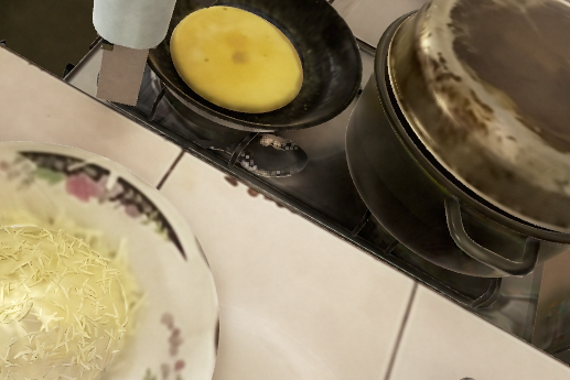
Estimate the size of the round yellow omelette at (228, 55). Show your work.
Real size ~ 13.8 cm
Opposite edges: (174, 28), (299, 91)
Size in pixels = sqrt((299 - 174)**2 + (91 - 28)**2) = 140 px
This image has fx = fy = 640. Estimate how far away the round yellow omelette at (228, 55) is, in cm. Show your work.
Depth = focal length * real size / size in pixels = 640 * 13.8 / 140 = 63.1 cm
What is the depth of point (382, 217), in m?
0.560
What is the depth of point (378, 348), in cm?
44.3
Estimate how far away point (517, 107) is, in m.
0.466
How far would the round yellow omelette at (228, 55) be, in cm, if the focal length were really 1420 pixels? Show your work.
Depth = focal length * real size / size in pixels = 1420 * 13.8 / 140 = 140.0 cm
